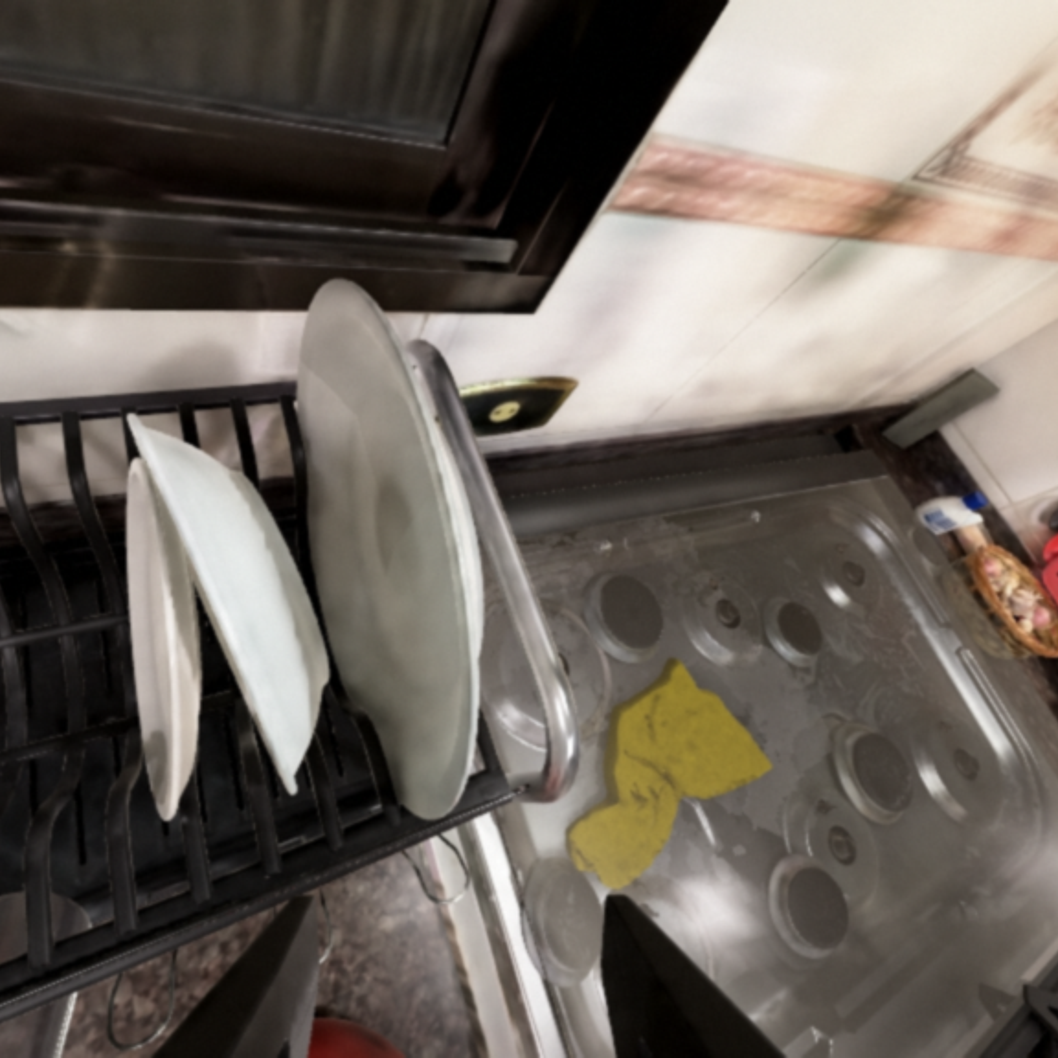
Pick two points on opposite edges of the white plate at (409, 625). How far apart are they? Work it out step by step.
True size ≈ 20.7 cm
Edge pixels: (340, 279), (447, 813)
Size in the image = √((447 - 340)² + (813 - 279)²) = 545 px
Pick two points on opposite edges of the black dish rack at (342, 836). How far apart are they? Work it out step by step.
True size ≈ 29.9 cm
Edge pixels: (102, 395), (173, 1008)
Size in the image = √((173 - 102)² + (1008 - 395)²) = 617 px
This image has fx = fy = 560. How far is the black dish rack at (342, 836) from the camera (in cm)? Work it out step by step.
Distance = focal length × true size / size in the image = 560 × 29.9 / 617 = 27.1 cm
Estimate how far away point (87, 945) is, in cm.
21.6
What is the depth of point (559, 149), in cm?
30.2
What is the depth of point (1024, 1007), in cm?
48.3
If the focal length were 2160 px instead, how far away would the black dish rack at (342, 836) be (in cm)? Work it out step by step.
Distance = focal length × true size / size in the image = 2160 × 29.9 / 617 = 104.7 cm
